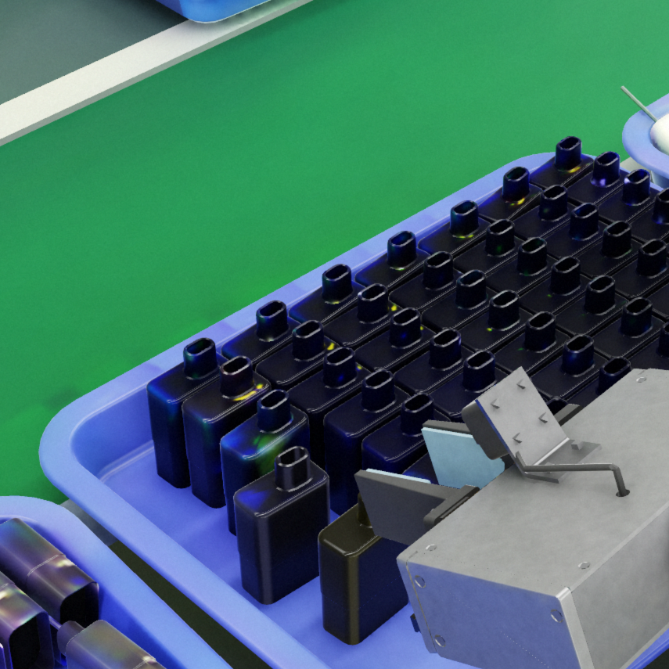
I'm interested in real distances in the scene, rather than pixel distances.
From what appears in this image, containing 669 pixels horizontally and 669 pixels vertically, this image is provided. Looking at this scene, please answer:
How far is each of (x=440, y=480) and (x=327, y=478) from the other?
2.43 inches

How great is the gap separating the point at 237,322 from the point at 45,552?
0.197 meters

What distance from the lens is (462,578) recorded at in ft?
2.216

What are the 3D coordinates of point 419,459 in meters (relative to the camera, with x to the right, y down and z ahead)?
(0.039, 0.058, 0.866)

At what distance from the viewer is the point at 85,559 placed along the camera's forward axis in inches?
33.64

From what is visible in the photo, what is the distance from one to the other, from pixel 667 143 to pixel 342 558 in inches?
16.24

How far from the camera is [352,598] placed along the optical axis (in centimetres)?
83.3

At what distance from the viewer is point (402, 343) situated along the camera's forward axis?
0.931 metres

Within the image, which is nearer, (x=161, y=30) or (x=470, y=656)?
(x=470, y=656)

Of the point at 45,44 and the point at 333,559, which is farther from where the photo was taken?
the point at 45,44

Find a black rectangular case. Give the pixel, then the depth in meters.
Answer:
(291, 534), 0.857 meters

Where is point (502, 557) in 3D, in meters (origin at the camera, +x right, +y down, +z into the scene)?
(0.061, 0.080, 0.676)

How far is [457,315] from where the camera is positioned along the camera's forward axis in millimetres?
951

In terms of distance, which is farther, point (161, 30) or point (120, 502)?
point (161, 30)

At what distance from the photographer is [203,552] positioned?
35.56 inches

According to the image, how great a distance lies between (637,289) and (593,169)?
0.342 ft

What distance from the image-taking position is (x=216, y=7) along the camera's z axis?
1.312m

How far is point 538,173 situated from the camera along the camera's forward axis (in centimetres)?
105.4
